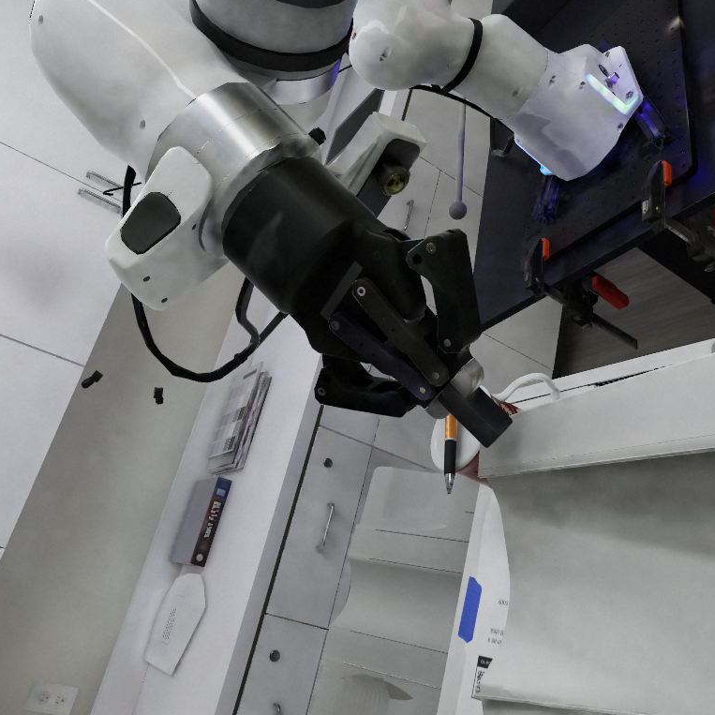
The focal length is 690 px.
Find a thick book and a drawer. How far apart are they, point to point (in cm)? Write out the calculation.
Thick book: pixel (198, 513), depth ≈ 194.0 cm
Drawer: pixel (321, 492), depth ≈ 166.9 cm
Gap in the image plane ≈ 39.4 cm
Depth gap = 194.0 − 166.9 = 27.1 cm
Straight-line distance = √(gap in the image plane² + depth gap²) = √(39.4² + 27.1²) = 47.8 cm
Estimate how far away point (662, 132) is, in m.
0.89
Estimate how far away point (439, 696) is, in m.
0.78
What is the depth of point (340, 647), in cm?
86.9
